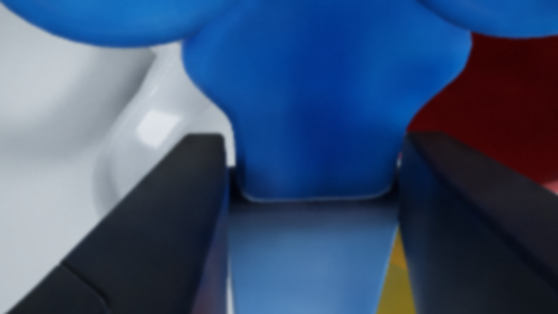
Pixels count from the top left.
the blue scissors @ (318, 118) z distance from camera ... 3.8in
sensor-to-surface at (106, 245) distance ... 3.0in
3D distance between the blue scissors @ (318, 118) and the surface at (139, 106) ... 5.0in
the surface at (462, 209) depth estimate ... 3.4in
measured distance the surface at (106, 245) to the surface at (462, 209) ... 1.2in
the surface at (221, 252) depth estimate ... 3.5in
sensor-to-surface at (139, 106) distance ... 8.6in
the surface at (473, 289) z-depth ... 3.4in
